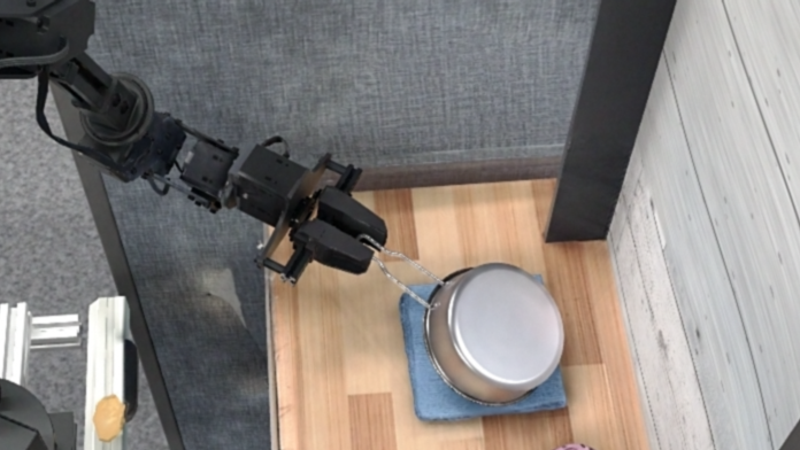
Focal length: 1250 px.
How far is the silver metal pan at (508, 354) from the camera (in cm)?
85.9
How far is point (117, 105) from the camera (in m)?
0.754
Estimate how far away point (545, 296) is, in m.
0.855
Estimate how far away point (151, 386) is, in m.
1.295
